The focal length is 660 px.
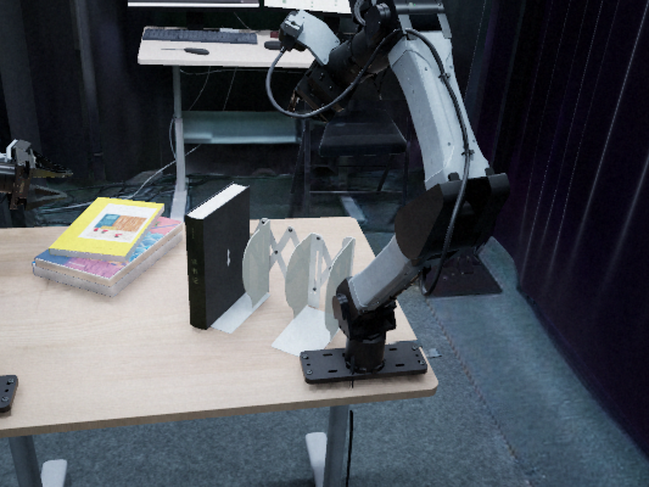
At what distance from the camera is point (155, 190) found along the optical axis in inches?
124.53

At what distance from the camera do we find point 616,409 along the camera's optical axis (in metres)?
2.000

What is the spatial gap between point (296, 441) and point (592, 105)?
1.316 m

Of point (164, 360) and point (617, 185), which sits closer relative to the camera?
point (164, 360)

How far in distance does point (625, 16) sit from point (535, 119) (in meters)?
0.731

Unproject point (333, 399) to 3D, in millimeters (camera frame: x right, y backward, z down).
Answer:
(13, -1010, 240)

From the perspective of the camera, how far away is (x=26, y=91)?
2747mm

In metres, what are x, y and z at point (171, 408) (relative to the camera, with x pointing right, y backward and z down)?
(-0.224, -0.969, 0.241)

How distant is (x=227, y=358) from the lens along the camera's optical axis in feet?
3.527

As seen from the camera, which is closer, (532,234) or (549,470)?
(549,470)

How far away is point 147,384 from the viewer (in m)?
1.011

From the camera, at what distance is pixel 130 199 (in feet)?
10.058

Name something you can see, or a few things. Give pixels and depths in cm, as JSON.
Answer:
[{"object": "black hardcover book", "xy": [213, 294], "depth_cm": 112.1}, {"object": "light grey expandable bookend", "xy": [313, 335], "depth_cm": 113.8}, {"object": "yellow book", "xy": [91, 231], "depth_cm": 128.2}]

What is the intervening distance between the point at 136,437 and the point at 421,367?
1044mm

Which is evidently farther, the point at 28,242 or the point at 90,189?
the point at 90,189

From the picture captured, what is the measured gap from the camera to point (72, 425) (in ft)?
3.072

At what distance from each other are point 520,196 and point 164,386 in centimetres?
203.3

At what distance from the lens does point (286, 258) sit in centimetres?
136.4
